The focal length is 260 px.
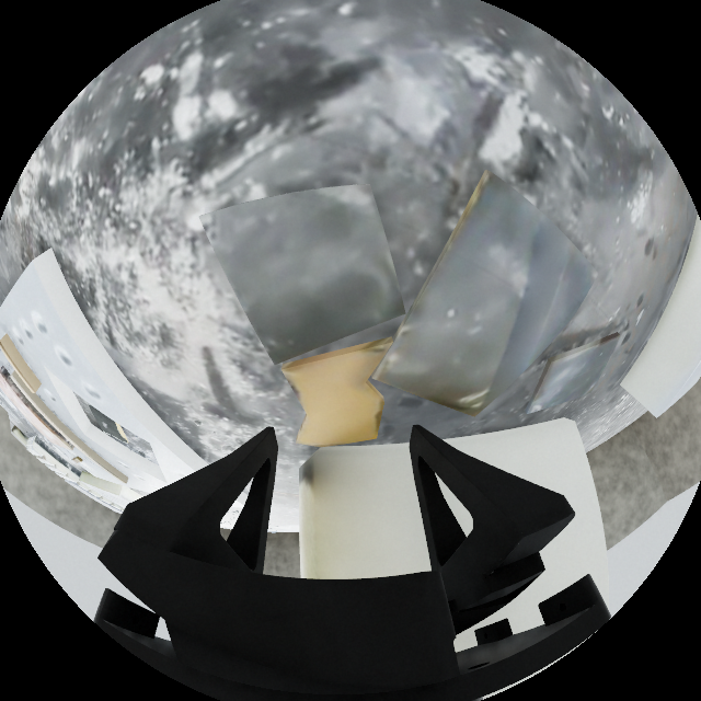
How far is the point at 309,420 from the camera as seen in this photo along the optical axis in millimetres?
113

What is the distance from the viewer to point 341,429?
4.72 inches

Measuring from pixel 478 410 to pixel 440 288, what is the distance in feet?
0.25

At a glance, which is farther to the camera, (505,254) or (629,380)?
(629,380)

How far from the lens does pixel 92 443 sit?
0.13m

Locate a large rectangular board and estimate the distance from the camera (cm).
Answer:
[64, 343], 6.4 cm

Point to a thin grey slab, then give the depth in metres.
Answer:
(473, 286), 0.074 metres

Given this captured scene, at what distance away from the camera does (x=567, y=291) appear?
0.07 meters

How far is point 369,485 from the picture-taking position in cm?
11.3

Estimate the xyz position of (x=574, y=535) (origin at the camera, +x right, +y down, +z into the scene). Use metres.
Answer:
(0.118, 0.097, 0.073)

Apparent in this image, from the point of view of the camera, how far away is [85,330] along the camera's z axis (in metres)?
0.07

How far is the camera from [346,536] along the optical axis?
94mm

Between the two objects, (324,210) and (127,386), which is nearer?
(324,210)

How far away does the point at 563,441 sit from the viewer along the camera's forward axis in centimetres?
12.4

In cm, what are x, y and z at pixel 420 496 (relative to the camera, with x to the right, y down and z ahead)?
(3.0, 6.2, 9.5)

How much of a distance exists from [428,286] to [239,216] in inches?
2.27

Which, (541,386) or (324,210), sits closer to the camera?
(324,210)

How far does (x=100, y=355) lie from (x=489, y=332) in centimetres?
16.9

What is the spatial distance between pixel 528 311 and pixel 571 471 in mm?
116
